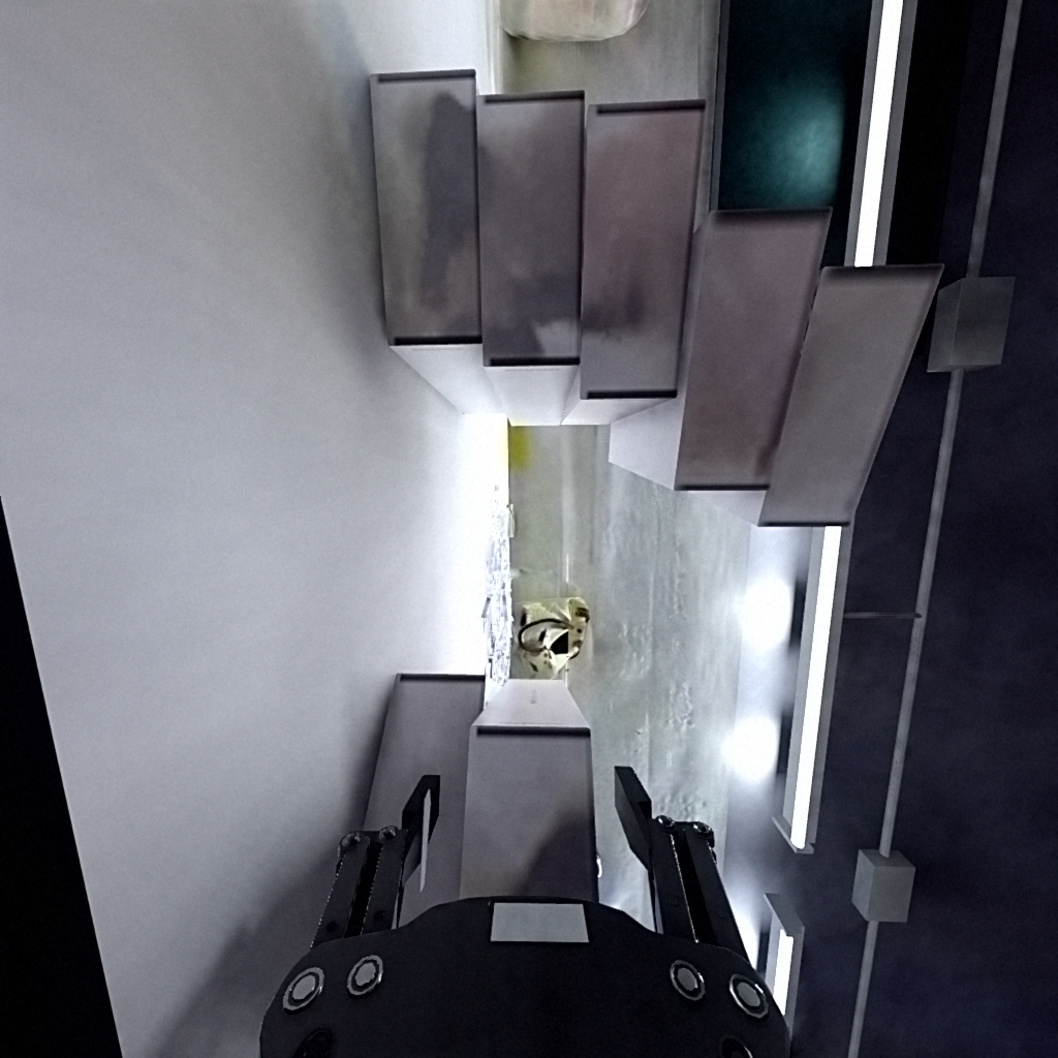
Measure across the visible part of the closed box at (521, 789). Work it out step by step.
Physical size ≈ 5.0 cm
Edge pixels: (466, 788), (593, 791)
Size in pixels = √((593 - 466)² + (791 - 788)²) = 127 px
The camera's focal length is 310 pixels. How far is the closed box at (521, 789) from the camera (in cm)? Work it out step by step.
Distance from the camera = focal length · physical size / size in pixels = 310 · 5.0 / 127 = 12.2 cm
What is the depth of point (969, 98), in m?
0.67
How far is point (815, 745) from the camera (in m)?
0.80
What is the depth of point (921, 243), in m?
0.70
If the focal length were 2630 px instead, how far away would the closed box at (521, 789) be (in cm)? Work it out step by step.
Distance from the camera = focal length · physical size / size in pixels = 2630 · 5.0 / 127 = 103.5 cm
